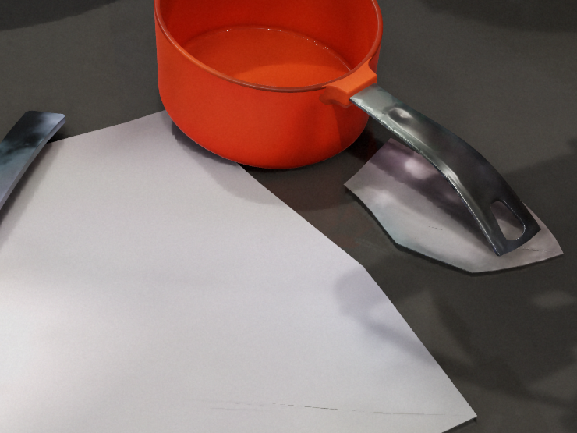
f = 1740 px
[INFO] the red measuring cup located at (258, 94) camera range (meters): 0.532
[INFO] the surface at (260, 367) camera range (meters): 0.478
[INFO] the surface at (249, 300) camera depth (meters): 0.501
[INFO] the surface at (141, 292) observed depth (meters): 0.507
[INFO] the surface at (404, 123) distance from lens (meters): 0.528
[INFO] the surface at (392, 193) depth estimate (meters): 0.538
